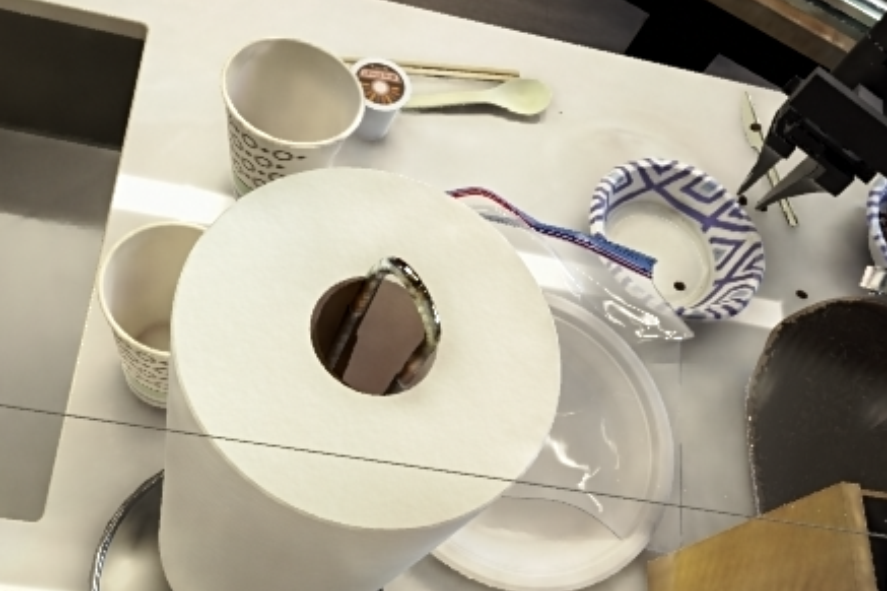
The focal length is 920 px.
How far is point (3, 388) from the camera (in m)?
0.779
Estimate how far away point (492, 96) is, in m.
0.786
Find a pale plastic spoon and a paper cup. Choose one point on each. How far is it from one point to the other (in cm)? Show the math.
Pale plastic spoon: at (534, 100), depth ≈ 80.0 cm
Paper cup: at (264, 86), depth ≈ 65.6 cm
Difference across the image ≈ 22.4 cm
Depth difference = 80.0 − 65.6 = 14.4 cm
Total distance = √(difference across the image² + depth difference²) = √(22.4² + 14.4²) = 26.6 cm
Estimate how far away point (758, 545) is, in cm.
53.8
